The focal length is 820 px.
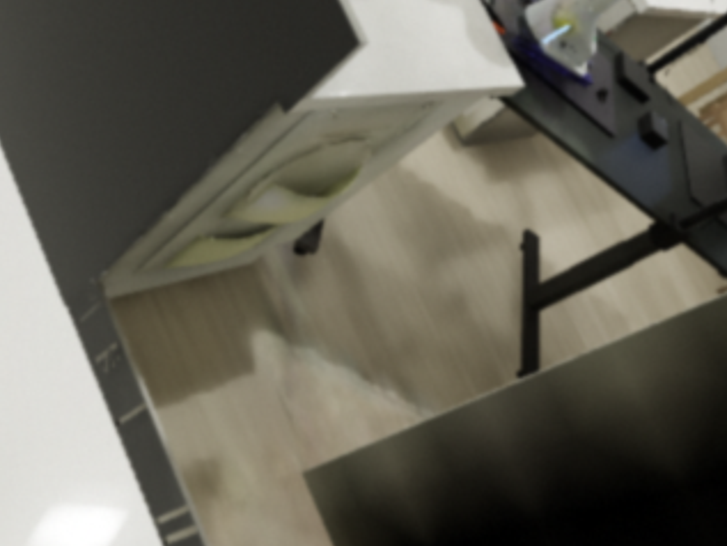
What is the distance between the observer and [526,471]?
1.109 meters

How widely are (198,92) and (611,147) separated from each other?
44.27 inches

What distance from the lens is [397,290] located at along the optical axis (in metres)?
2.629

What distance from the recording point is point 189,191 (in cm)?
150.1

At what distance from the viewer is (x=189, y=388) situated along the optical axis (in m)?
2.024

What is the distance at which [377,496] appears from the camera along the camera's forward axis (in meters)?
1.323

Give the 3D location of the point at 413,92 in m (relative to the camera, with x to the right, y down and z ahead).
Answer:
(0.091, -0.324, 1.460)

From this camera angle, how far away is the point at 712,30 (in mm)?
2268

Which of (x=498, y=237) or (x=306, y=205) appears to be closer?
(x=306, y=205)

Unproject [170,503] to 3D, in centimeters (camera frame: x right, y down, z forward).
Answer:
(-40.9, 49.0, 176.9)

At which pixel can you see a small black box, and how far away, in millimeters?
(627, 72), 2255 millimeters

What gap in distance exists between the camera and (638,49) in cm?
294.2

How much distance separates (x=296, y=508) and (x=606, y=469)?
3.953 ft

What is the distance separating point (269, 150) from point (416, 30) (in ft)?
1.204

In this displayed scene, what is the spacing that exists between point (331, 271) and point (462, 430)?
53.05 inches

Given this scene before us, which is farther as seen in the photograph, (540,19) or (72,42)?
(540,19)

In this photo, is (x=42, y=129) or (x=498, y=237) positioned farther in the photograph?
(x=498, y=237)

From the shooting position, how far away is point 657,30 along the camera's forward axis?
2.816 metres
